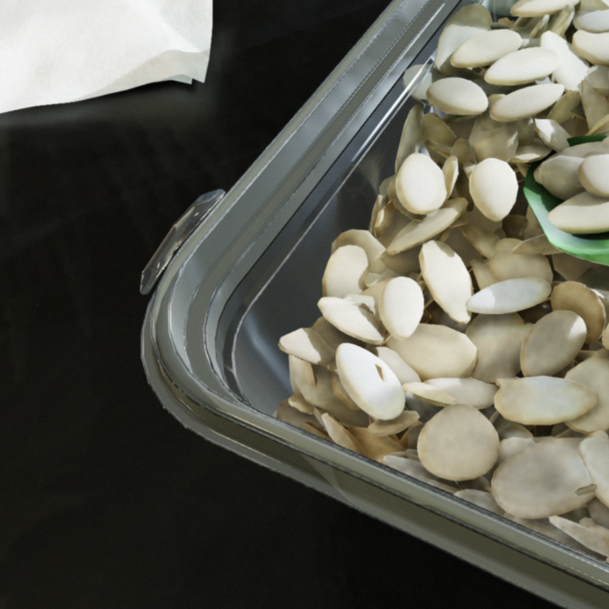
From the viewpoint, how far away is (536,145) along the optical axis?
19.9cm

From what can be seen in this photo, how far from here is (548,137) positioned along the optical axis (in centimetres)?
19.3

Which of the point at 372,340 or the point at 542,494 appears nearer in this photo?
the point at 542,494

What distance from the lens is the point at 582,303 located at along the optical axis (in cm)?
17.5

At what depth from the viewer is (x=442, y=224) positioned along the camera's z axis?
0.619 feet

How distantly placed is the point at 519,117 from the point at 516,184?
1.6cm

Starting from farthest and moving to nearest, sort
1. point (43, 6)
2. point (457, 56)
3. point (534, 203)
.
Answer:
1. point (43, 6)
2. point (457, 56)
3. point (534, 203)

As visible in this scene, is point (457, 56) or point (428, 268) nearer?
point (428, 268)

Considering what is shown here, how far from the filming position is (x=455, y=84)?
0.667ft

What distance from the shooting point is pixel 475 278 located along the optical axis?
196 mm

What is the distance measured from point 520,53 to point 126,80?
165mm

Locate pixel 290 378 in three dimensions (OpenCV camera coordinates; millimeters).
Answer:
(-3, 16, 181)

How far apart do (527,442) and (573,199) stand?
0.06 m

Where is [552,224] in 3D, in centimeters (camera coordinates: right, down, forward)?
(5.5, -1.8, 18.3)

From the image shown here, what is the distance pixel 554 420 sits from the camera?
15.4 cm

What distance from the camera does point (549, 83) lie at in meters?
0.20

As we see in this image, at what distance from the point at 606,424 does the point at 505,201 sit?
0.185 ft
